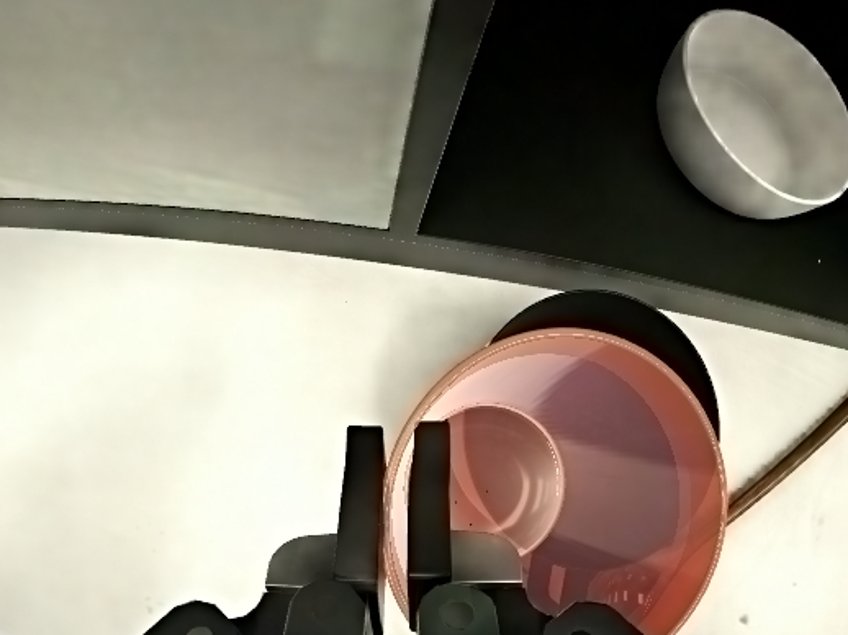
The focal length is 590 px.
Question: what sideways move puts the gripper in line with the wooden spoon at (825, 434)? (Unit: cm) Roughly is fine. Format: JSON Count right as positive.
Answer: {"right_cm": 29}

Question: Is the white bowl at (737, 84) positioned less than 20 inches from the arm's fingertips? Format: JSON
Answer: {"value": true}

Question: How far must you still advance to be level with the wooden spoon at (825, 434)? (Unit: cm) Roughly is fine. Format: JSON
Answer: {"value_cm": 16}

